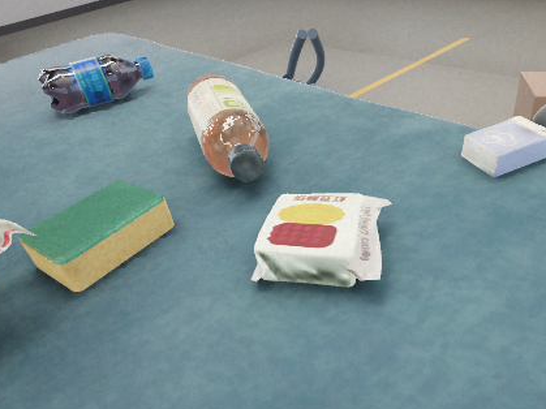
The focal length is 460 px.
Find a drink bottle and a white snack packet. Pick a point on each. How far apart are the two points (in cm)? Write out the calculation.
Drink bottle: pixel (85, 77), depth ≈ 63.6 cm
White snack packet: pixel (299, 236), depth ≈ 33.2 cm
Offset across the image ≈ 38.8 cm
Depth offset = 63.6 − 33.2 = 30.4 cm
Total distance = √(offset across the image² + depth offset²) = √(38.8² + 30.4²) = 49.3 cm
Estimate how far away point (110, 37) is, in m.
1.00
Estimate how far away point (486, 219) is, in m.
0.37
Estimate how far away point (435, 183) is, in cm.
42.3
